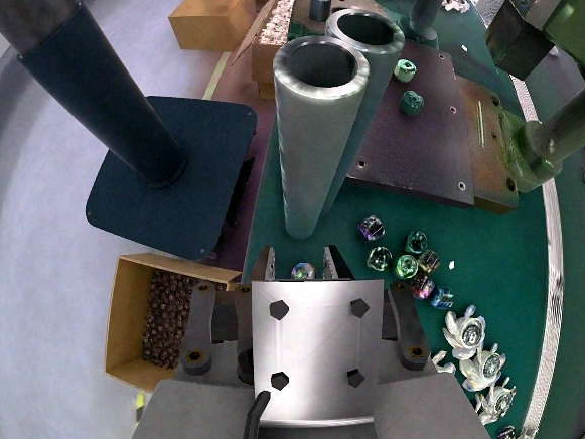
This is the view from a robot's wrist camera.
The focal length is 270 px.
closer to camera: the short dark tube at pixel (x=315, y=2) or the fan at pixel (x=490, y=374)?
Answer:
fan
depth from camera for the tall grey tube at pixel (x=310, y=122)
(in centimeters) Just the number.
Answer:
6.4
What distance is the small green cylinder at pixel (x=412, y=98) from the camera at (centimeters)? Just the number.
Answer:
19.5
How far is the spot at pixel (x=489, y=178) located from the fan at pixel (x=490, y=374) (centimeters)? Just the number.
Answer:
18.9
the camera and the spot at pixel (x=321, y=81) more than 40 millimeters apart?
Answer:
yes
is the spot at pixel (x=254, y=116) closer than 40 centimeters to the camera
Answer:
no
